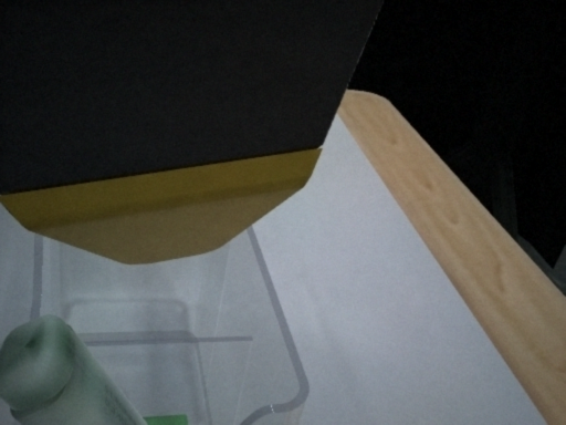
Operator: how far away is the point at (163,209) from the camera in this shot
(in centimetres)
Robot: 7.0
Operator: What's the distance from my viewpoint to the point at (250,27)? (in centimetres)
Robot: 6.1
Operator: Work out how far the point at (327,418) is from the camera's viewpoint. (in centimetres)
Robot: 25.7
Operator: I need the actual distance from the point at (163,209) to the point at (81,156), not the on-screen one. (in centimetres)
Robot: 1.1
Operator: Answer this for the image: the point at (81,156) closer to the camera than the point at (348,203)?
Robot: Yes
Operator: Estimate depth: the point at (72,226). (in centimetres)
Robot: 6.8
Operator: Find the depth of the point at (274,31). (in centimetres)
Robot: 6.2
